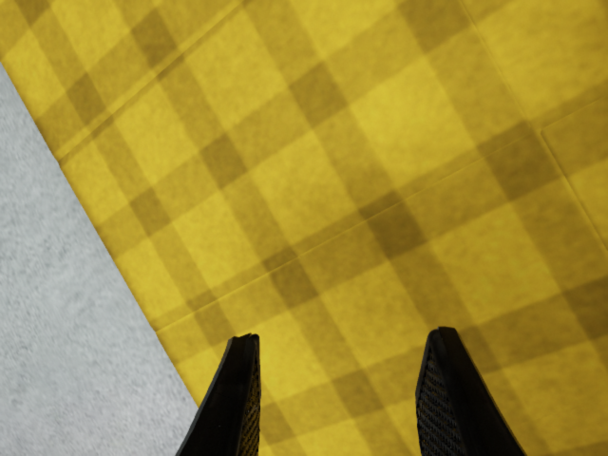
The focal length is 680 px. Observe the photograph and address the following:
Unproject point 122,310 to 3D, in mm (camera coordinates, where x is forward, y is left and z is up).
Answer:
(269, 72, -33)

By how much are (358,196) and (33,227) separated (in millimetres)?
155

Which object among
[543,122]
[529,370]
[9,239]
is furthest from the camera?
[9,239]

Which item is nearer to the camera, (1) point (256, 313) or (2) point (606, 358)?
(2) point (606, 358)

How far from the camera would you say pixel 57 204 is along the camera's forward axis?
0.884 feet

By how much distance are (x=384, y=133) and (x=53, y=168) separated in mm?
143

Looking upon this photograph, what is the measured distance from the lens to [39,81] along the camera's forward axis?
9.68 inches

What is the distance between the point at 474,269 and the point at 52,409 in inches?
8.73

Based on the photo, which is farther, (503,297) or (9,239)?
(9,239)

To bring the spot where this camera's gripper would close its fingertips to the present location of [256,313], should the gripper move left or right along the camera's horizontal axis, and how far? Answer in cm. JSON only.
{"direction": "left", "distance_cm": 2.3}

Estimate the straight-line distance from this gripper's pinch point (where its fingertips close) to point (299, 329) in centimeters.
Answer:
9.3

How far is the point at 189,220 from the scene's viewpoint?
0.23m

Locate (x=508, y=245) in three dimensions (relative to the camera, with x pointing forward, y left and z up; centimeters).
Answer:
(17.6, -5.3, -0.5)

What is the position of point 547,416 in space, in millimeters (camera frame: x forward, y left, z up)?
(185, -67, -52)

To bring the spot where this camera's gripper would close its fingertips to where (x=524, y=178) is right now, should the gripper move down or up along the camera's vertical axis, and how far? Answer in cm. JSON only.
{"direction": "up", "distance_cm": 3.8}

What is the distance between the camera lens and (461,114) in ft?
0.56

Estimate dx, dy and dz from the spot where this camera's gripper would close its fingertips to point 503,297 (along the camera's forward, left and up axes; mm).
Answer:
(54, -46, 7)

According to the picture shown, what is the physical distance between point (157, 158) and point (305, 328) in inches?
2.97

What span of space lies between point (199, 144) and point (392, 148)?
6.7 centimetres

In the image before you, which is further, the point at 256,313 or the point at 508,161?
the point at 256,313

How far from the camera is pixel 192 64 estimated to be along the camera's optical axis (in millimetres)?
209

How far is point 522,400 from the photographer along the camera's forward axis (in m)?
0.19

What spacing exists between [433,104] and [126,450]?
20.8 centimetres

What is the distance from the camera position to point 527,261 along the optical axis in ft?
0.57

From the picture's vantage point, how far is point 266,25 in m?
0.19

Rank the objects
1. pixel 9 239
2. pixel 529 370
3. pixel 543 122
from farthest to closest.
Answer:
1. pixel 9 239
2. pixel 529 370
3. pixel 543 122

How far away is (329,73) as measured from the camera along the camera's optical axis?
0.614ft
